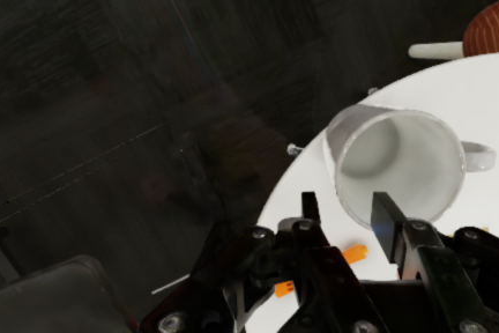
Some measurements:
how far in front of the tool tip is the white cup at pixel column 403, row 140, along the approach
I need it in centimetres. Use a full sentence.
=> Ignoring sideways offset, the white cup at pixel column 403, row 140 is ahead of the fingertips along the gripper's pointing direction by 13.8 centimetres.
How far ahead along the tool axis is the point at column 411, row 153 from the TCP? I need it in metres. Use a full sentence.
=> Moving straight along its axis, the tool tip reaches the level of the point at column 411, row 153 after 0.119 metres.
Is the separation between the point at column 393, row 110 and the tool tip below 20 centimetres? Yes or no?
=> yes
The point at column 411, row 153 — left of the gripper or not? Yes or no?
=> no
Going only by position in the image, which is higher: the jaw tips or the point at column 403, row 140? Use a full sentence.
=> The point at column 403, row 140 is higher in the image.
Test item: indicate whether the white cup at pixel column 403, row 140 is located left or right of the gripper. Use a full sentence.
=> Relative to the gripper, the white cup at pixel column 403, row 140 is on the right.
